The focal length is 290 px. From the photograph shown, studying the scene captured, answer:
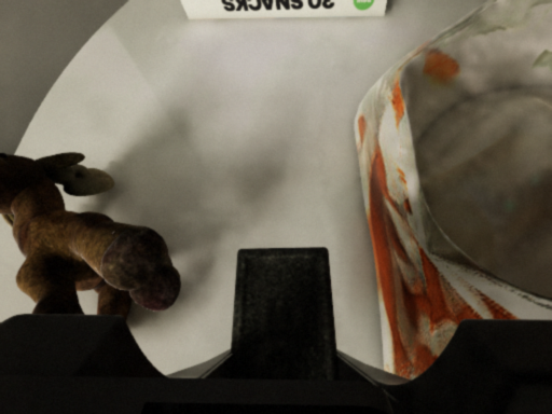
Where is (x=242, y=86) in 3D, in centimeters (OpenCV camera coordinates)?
(-3.6, -12.8, 31.3)

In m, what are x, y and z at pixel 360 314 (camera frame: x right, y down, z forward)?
(0.060, 0.076, 0.208)

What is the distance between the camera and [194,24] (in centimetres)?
36.7

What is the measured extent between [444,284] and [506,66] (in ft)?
0.70

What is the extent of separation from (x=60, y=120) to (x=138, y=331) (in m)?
0.26

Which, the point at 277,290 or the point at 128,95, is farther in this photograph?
the point at 128,95

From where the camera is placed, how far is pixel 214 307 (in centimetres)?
22.4

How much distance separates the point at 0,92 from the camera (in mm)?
530

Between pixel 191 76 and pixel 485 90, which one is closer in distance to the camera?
pixel 485 90

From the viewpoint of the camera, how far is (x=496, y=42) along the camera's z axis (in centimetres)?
23.5

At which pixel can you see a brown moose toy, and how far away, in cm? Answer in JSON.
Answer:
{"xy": [126, 251], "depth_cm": 15.0}

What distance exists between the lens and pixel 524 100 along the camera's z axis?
244 mm

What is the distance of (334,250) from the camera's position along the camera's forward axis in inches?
9.00

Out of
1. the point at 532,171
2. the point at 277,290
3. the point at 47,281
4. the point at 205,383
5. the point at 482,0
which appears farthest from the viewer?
the point at 482,0

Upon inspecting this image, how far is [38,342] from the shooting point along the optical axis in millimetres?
42

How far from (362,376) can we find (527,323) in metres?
0.06

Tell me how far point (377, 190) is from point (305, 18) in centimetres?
24.9

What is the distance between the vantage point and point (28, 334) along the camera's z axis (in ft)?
0.14
